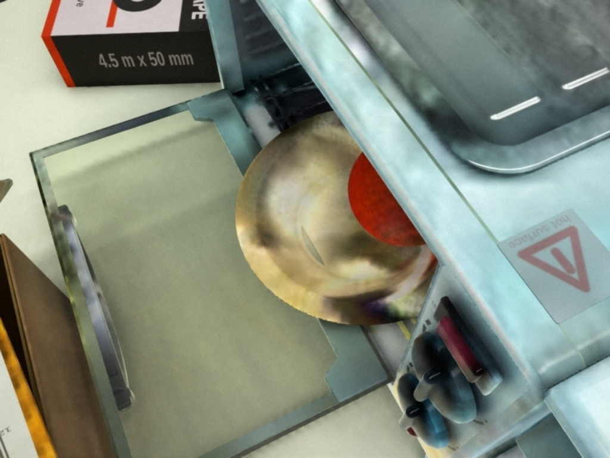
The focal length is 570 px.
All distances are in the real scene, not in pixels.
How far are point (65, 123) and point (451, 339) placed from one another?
1.344 feet

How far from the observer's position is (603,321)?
170 mm

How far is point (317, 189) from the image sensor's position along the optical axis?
0.383 meters

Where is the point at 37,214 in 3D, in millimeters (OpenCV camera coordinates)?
(-205, -11, 437)

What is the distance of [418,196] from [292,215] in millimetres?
182

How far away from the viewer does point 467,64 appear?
23.2 cm

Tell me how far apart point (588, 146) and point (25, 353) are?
25.7 centimetres

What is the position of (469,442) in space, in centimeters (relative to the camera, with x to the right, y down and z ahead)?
(6.9, 9.0, 23.9)

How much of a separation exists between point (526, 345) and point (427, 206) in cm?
5.4

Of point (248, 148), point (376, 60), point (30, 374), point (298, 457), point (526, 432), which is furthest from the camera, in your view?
point (248, 148)

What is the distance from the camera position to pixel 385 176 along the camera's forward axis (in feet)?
0.677

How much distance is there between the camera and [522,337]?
168mm

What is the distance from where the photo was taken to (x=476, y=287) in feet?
0.581

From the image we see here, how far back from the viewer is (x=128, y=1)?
47.5 centimetres

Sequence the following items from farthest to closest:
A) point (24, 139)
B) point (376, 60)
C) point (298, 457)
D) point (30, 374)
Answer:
point (24, 139), point (298, 457), point (30, 374), point (376, 60)

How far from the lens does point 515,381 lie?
6.90 inches

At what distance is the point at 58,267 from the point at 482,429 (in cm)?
31.9

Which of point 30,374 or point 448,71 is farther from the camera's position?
point 30,374

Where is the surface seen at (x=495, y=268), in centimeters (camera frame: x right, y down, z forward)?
(6.0, 1.2, 17.9)

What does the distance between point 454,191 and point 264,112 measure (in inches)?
10.32

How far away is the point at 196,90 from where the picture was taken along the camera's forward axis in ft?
1.641

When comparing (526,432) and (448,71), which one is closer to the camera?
(526,432)

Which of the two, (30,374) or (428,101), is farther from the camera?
(30,374)
